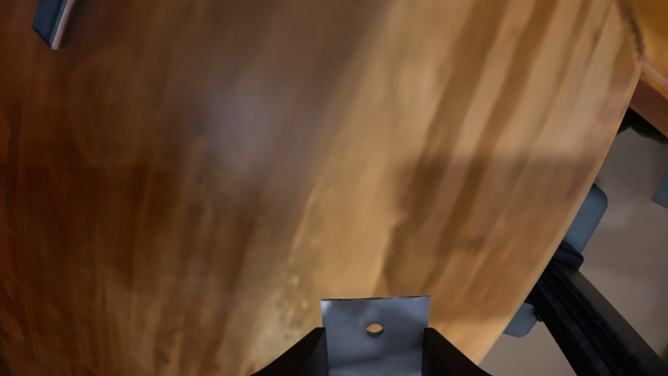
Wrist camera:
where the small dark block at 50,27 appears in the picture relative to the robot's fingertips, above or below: above
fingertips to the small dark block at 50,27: 0.185 m
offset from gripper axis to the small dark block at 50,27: left 0.144 m / up 0.110 m
